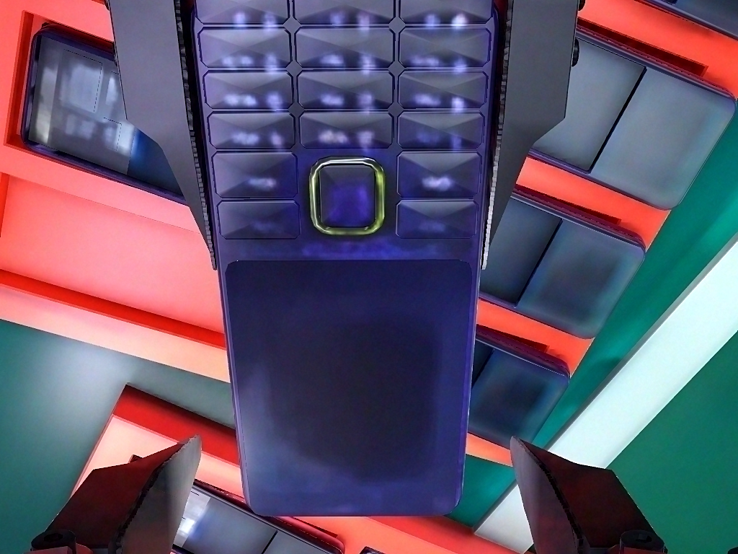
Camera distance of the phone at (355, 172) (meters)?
0.153 meters or so.
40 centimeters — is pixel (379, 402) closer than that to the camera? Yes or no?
yes
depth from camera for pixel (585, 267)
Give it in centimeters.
About 35.4 centimeters.
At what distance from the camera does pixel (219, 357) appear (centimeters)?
Pixel (219, 357) sits about 39.3 centimeters away.
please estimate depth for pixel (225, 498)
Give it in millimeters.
It's about 436 millimeters away.
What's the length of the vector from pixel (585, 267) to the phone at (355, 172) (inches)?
They're about 8.8 inches apart.
